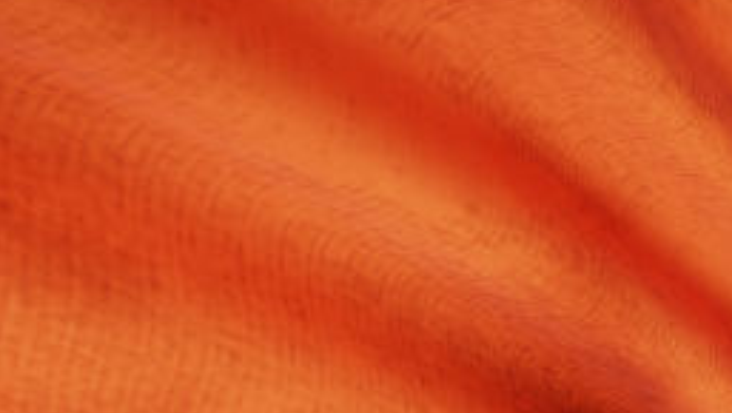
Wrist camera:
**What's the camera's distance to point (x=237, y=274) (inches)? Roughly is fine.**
6 in

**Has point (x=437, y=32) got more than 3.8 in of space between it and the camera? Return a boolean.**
true

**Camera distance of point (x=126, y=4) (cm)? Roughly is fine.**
13 cm

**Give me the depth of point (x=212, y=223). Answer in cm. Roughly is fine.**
16 cm

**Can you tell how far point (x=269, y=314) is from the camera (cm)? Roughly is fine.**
16 cm

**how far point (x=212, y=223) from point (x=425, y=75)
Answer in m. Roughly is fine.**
0.03 m

